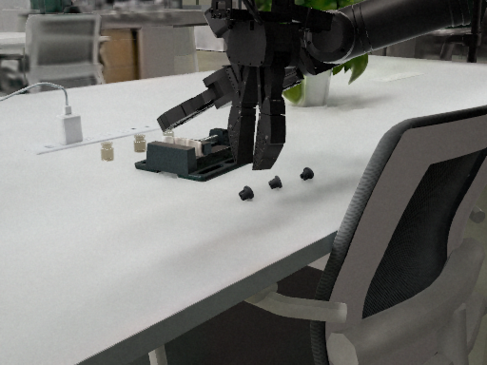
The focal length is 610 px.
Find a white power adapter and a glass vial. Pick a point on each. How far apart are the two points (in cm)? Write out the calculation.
White power adapter: at (69, 122), depth ≈ 108.2 cm
Glass vial: at (107, 152), depth ≈ 98.9 cm
Difference in the image plane ≈ 10.5 cm
Depth difference = 108.2 − 98.9 = 9.3 cm
Distance = √(difference in the image plane² + depth difference²) = √(10.5² + 9.3²) = 14.0 cm
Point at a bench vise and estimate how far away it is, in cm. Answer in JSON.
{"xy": [218, 160], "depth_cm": 95.8}
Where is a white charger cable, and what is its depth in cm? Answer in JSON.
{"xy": [67, 108], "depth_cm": 108.2}
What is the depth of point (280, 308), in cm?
70.3
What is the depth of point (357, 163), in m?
0.99
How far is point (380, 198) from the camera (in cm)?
66.3
